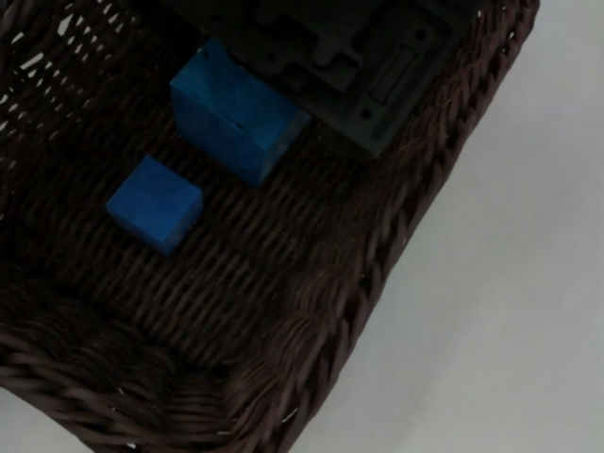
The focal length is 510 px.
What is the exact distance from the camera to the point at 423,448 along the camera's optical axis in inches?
9.85

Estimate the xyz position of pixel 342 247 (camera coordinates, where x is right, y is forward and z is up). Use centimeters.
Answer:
(1.8, 22.4, -0.9)

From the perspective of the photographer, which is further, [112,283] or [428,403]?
[428,403]

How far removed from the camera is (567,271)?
290 millimetres

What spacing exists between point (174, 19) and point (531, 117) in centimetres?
22.5

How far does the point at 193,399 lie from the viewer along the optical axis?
20.1 centimetres

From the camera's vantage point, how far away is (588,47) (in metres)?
0.34

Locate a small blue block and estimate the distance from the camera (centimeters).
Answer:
[151,193], 21.7 centimeters

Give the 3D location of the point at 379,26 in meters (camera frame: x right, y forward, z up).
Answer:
(0.025, 0.160, 0.063)

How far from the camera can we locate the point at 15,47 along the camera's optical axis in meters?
0.21

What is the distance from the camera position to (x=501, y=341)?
27.2 cm

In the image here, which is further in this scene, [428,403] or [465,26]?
[428,403]

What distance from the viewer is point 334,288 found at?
0.20 meters

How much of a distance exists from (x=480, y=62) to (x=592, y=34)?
162 mm

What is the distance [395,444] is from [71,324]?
6.36 inches

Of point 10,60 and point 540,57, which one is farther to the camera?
point 540,57

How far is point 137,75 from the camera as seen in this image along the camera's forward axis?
276 millimetres

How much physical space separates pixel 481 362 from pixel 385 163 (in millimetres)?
117
